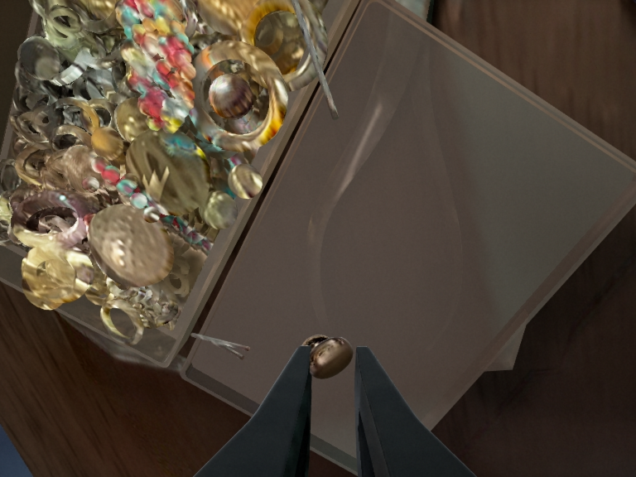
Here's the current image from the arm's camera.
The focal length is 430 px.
Input: Give me the depth of the multicoloured bead bracelet at <166, 31>.
[a] 6.6 inches
[b] 2.5 inches
[c] 4.0 inches
[d] 10.8 inches
Output: c
Input: Now find how far the shiny rounded earring at <330, 358> is from the beige oval disc at <142, 245>.
[a] 2.7 inches
[b] 5.1 inches
[c] 9.5 inches
[d] 1.5 inches
Output: a
Input: Is it the case that the shiny rounded earring at <330, 358> lies farther from the camera than the beige oval disc at <142, 245>?
[a] Yes
[b] No
Output: b
Input: Pixel <575, 361>: less than 3 inches from camera?
[a] No
[b] Yes
Output: a
Input: Taking pixel <517, 29> as the reference, how far behind it is pixel <603, 437> in depth?
[a] 0.5 inches
[b] 0.9 inches
[c] 1.7 inches
Output: c
